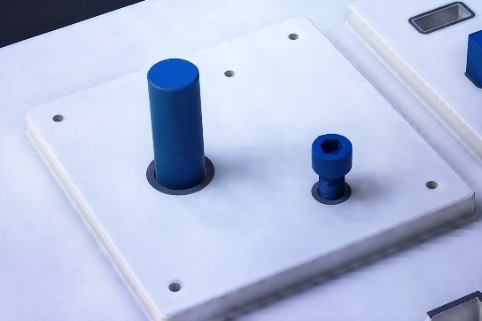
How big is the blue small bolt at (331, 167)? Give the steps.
Actual size ≈ 2.2 cm
Edge pixels: (331, 134), (331, 200)
Apparent size = 200 - 134 = 66 px
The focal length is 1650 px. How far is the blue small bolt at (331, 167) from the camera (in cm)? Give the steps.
Depth = focal length · actual size / apparent size = 1650 · 2.2 / 66 = 55.0 cm
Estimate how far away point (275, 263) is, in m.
0.498
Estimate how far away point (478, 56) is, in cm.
55.2
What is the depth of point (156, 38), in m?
0.602
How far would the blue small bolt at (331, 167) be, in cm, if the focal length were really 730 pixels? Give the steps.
Depth = focal length · actual size / apparent size = 730 · 2.2 / 66 = 24.3 cm
